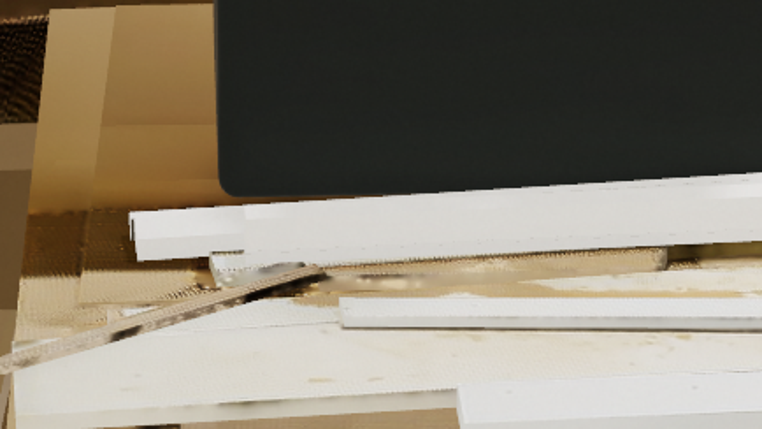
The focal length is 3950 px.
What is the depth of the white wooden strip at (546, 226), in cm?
289.2
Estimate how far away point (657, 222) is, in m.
2.85
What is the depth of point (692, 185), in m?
2.92
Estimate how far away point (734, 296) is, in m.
2.81
